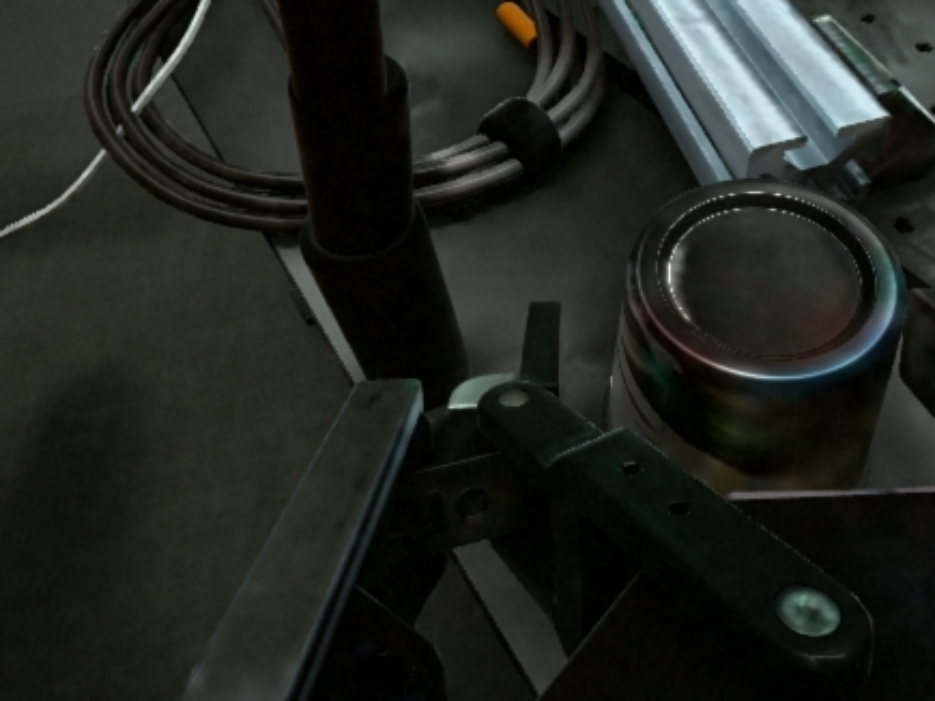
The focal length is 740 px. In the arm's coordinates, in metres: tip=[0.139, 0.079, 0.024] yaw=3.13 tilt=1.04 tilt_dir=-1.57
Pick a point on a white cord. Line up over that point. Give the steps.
White cord: at (76, 186)
Where the gripper would land: (711, 399)
Error right in the picture ≈ -0.222 m
Error up in the picture ≈ 0.105 m
Picture right, in the arm's axes = (cos(yaw), sin(yaw)) = (cos(3.13), sin(3.13)) = (-1.000, 0.012)
Picture up, in the arm's axes = (-sin(yaw), cos(yaw)) = (-0.012, -1.000)
Move = error right × picture right + error up × picture up = -0.222 × (-1.000, 0.012) + 0.105 × (-0.012, -1.000) = (0.221, -0.108) m
Goal = tip + move = (0.139, 0.079) + (0.221, -0.108) = (0.360, -0.029) m
Distance to move = √(0.221² + (-0.108)²) = 0.246 m
Lined up to begin with (within 0.02 m)? 0.246 ≥ 0.02, so no
